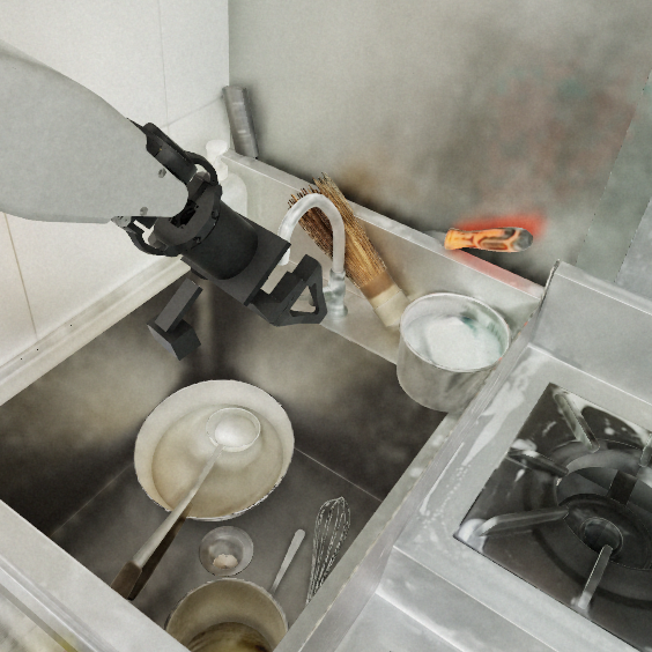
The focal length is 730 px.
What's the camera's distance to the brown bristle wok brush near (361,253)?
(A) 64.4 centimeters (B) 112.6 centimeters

(B) 112.6 centimeters

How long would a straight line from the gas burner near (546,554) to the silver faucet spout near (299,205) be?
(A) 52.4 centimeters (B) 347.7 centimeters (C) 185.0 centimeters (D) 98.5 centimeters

(A) 52.4 centimeters

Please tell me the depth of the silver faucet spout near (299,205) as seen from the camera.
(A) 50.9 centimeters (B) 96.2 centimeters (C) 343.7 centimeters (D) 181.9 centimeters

(B) 96.2 centimeters

